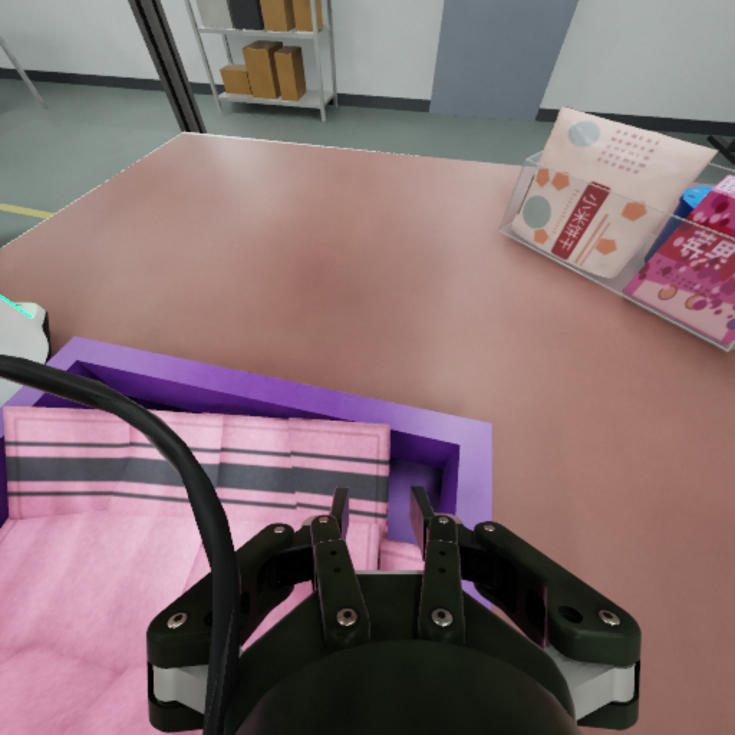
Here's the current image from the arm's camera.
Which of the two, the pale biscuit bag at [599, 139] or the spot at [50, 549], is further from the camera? The pale biscuit bag at [599, 139].
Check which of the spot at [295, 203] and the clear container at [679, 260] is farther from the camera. The spot at [295, 203].
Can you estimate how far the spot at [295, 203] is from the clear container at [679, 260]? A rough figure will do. 0.52 meters.
